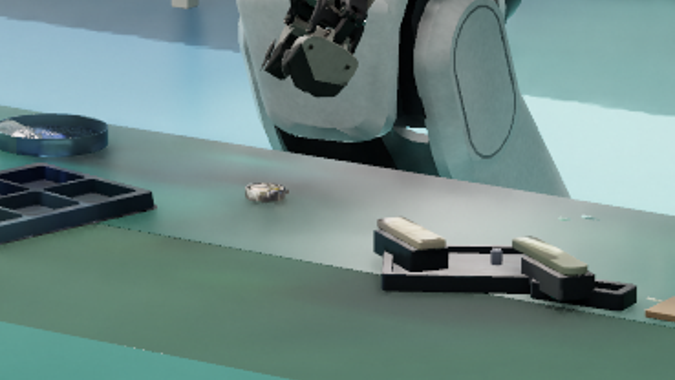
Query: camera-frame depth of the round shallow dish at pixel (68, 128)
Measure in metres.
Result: 3.87 m
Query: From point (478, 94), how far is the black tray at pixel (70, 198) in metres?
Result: 0.49 m
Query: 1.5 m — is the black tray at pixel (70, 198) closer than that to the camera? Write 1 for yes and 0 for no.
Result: 0
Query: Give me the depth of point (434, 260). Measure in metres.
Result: 3.37 m
